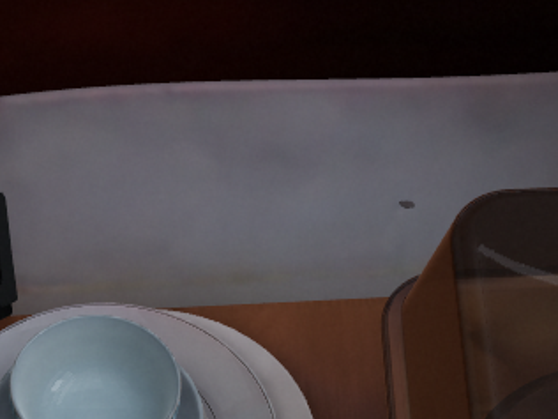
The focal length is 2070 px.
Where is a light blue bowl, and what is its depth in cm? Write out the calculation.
Position in the image: (55, 391)
Endpoints: (10, 388), (181, 388)
Span in pixels = 181 - 10 = 171 px
True span ≈ 11.6 cm
Depth = focal length * true span / span in pixels = 2070 * 11.6 / 171 = 140.4 cm
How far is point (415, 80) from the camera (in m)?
1.772
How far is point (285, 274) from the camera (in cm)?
165.5
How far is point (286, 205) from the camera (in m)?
1.695
